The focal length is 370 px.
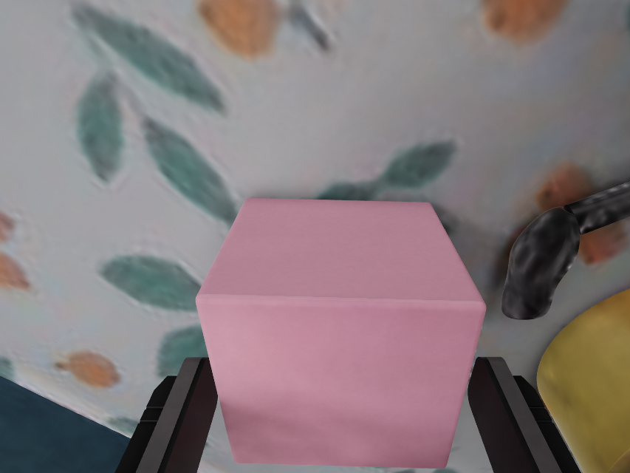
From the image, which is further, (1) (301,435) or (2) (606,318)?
(2) (606,318)

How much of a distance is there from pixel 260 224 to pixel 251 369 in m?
0.044

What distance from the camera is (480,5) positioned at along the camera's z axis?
0.104m

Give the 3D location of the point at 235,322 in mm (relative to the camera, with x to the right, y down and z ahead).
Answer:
(-19, 21, 90)

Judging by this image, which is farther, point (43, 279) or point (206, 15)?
point (43, 279)

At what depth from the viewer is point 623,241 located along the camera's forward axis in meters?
0.141

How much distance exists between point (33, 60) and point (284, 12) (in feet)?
0.264

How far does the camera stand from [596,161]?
0.125 metres

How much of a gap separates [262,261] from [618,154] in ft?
0.419

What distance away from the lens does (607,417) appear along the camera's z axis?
0.436 feet

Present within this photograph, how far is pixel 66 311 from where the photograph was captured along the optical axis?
0.563 feet

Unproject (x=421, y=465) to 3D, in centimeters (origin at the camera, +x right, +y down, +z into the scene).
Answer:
(3.5, 7.5, 11.9)

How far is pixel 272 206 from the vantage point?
0.429ft

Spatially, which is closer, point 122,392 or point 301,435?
point 301,435

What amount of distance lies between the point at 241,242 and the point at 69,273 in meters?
0.098

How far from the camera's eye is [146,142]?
130 millimetres

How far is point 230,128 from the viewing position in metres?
0.126
